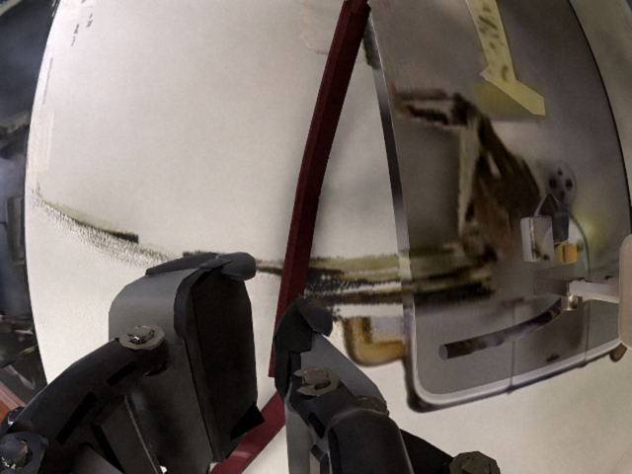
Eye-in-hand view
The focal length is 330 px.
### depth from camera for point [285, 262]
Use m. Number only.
0.146

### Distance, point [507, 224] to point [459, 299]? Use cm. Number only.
4.8

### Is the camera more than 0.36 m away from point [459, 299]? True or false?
False

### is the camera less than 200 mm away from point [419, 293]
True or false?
True

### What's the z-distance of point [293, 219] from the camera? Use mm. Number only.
147

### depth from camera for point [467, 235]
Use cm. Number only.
15.7

